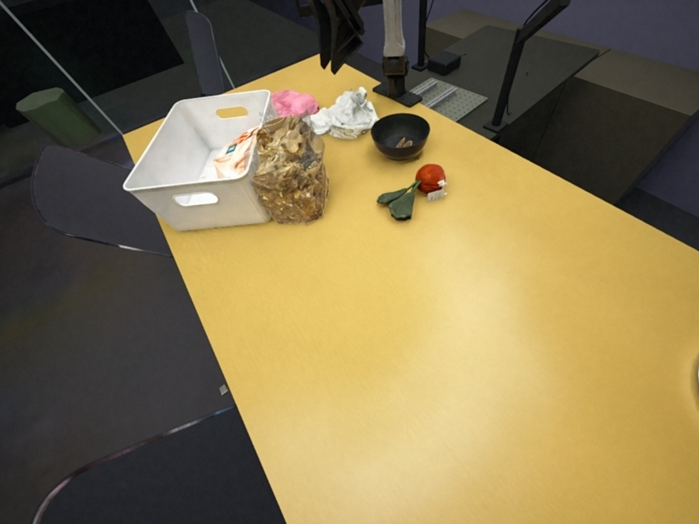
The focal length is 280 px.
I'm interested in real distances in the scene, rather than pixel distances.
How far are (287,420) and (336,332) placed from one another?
17.1 centimetres

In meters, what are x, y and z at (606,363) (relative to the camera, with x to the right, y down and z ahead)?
(0.449, 0.179, 0.443)

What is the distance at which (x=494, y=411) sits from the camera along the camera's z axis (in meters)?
0.440

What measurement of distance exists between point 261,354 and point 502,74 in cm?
148.0

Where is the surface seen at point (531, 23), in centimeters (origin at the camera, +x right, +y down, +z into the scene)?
(46.7, -60.6, 67.1)

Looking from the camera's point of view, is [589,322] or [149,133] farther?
[149,133]

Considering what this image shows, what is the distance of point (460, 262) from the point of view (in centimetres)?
60.1

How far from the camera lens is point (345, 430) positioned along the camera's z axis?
1.539 ft

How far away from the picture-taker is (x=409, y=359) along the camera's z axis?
1.676 feet

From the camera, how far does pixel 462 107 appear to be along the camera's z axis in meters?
1.090

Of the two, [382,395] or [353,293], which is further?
[353,293]

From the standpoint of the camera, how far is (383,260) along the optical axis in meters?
0.640

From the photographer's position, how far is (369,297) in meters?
0.596

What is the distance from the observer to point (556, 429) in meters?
0.411

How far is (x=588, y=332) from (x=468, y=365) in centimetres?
23.4

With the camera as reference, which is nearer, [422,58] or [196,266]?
[196,266]

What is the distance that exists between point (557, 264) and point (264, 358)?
0.636 meters
